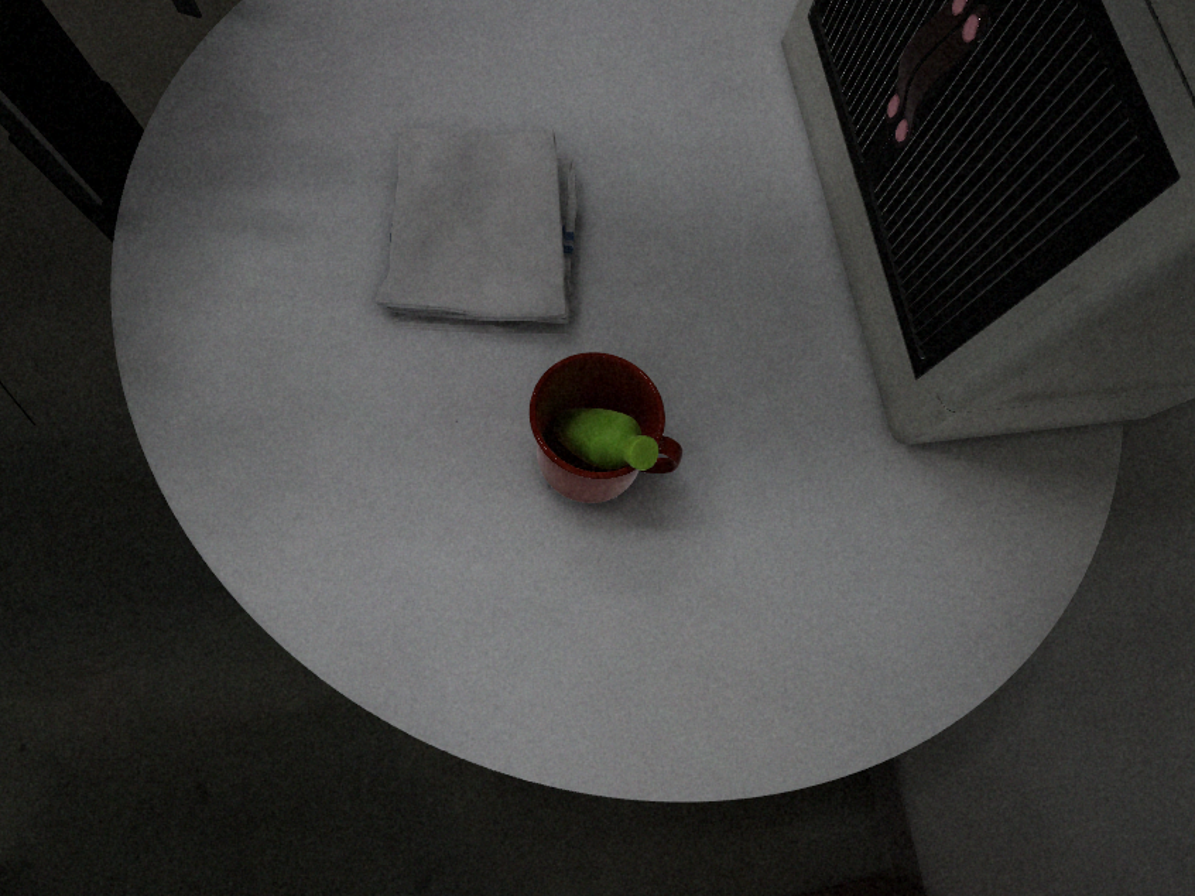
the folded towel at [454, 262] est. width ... 147 mm.
